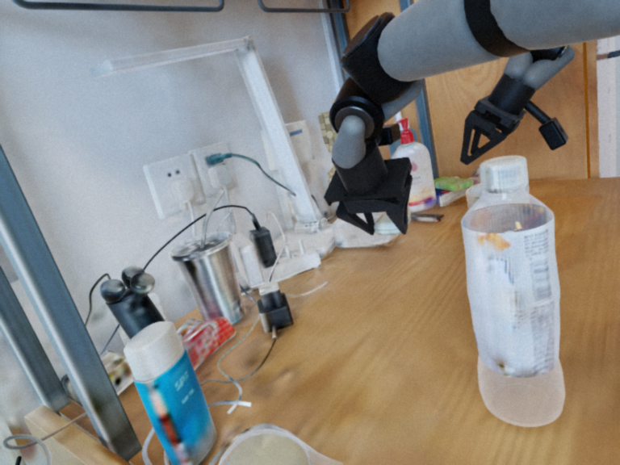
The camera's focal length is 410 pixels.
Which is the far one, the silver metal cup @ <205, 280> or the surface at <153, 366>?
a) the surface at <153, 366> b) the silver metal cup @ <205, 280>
b)
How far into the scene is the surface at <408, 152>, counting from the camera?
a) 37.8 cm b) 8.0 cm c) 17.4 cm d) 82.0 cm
d)
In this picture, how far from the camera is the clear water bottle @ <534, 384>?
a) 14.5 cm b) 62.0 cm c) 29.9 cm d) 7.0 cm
c)
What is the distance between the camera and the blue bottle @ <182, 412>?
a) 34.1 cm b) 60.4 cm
a)
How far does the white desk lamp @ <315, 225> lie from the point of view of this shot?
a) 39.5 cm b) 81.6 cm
b)
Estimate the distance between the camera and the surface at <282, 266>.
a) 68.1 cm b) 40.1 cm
a)
